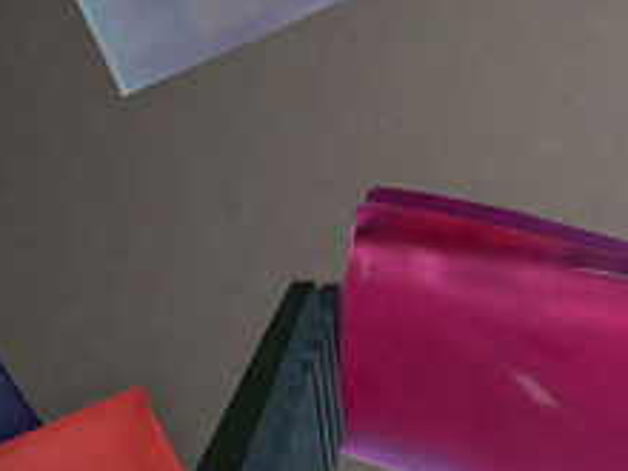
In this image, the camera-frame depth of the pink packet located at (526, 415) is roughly 103 mm.
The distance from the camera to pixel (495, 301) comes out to 96 mm.
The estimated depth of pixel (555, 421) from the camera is 102 mm.
